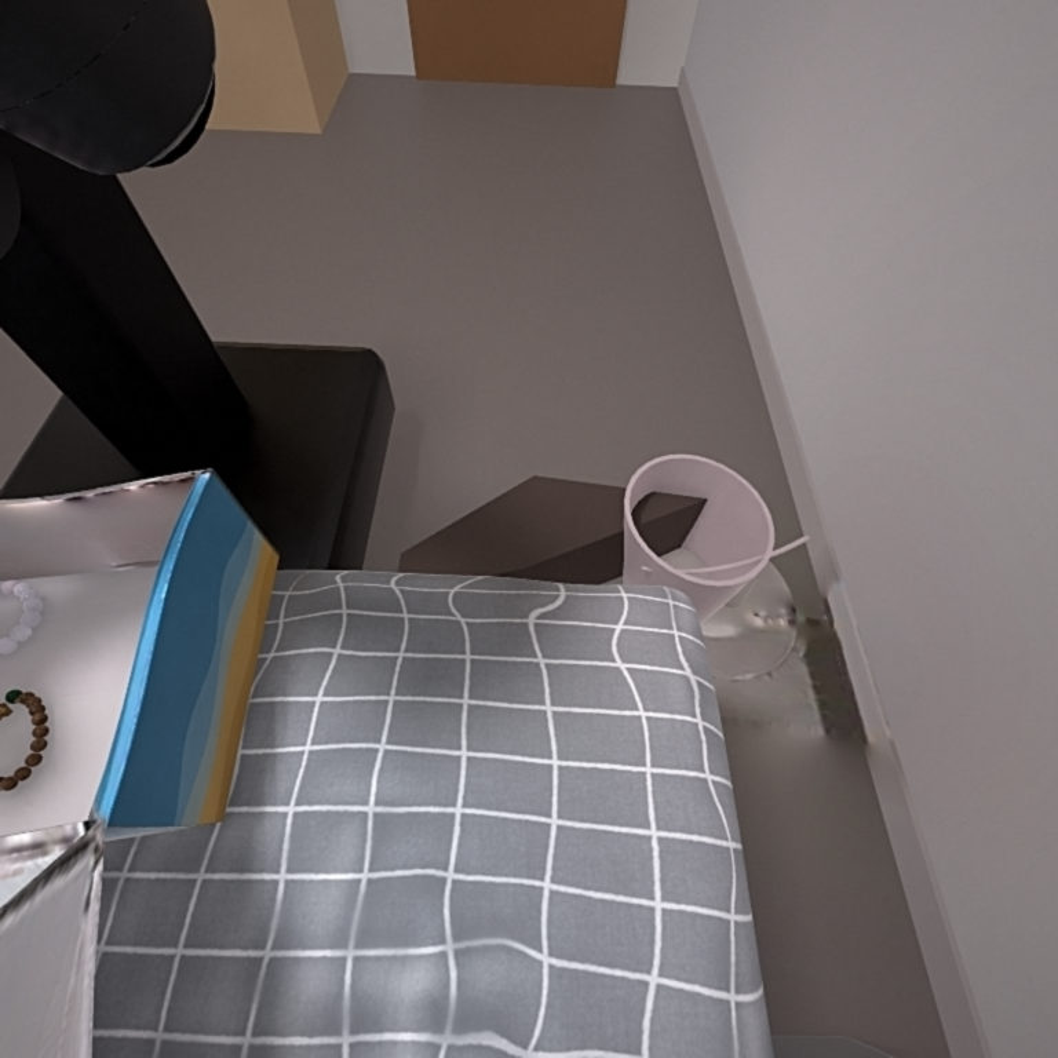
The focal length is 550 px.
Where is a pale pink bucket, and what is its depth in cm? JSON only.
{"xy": [726, 518], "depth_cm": 97.6}
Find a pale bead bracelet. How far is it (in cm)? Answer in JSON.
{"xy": [30, 613], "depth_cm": 44.9}
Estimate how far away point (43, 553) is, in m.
0.45
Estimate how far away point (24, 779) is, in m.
0.38
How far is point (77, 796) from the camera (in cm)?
37.7
